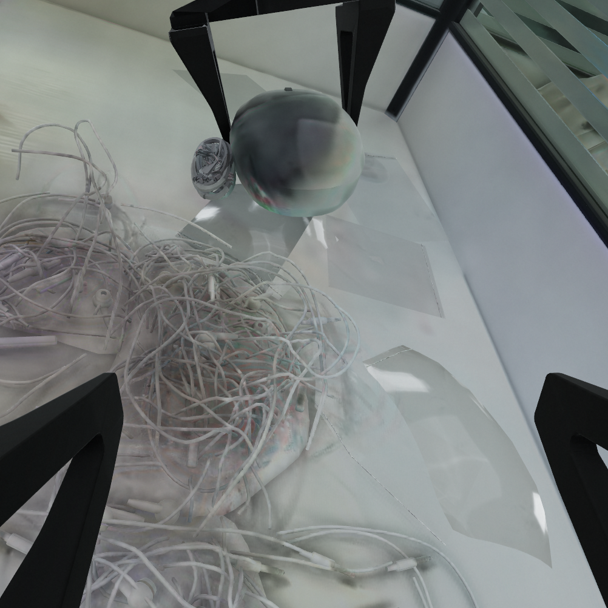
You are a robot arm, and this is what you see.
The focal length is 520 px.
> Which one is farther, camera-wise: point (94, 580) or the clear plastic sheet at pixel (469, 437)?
The clear plastic sheet at pixel (469, 437)
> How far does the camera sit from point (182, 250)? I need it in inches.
15.3 in
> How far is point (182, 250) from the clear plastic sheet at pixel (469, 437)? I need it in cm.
24.3 cm
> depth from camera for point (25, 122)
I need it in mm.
438 mm
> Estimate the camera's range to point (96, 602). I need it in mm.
233 mm
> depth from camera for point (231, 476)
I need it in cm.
29.2 cm
